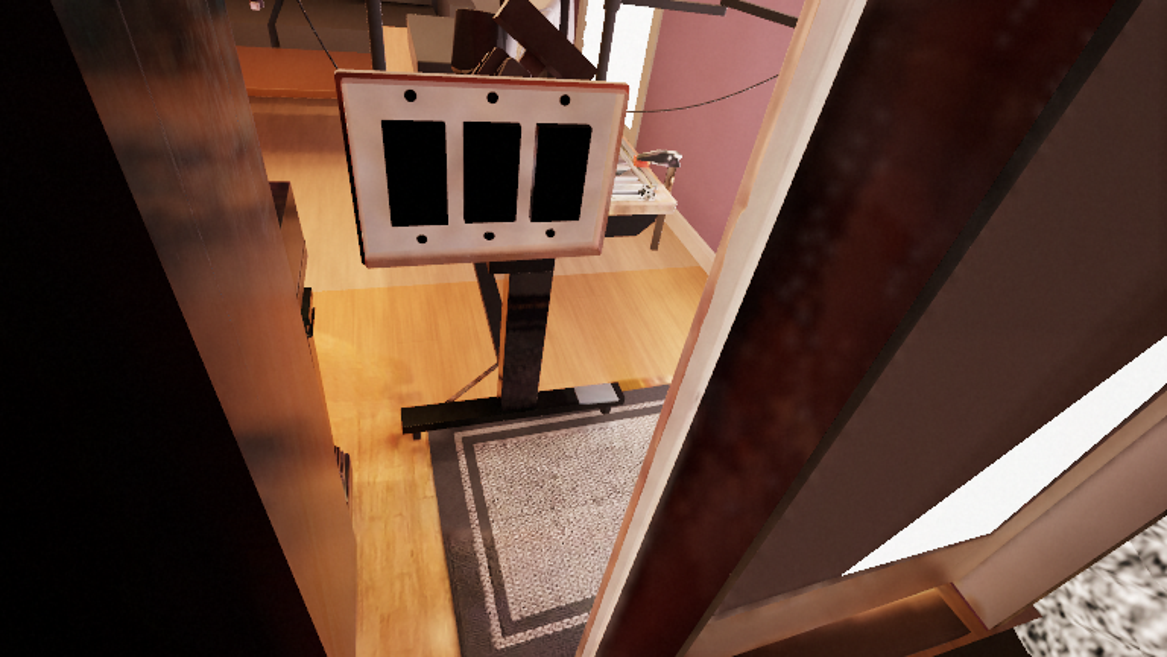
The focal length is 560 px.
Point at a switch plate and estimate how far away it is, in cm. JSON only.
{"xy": [424, 193], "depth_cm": 35.3}
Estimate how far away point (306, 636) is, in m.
0.768
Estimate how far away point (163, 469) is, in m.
0.498
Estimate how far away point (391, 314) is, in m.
1.985
